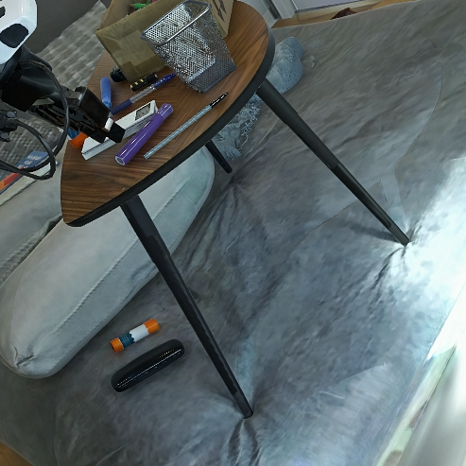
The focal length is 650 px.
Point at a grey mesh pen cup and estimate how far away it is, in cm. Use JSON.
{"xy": [208, 81], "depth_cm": 97.7}
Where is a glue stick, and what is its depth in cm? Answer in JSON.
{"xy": [136, 336], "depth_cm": 138.6}
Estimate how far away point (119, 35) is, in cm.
107.6
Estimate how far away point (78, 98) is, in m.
0.782
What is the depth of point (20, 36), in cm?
72.2
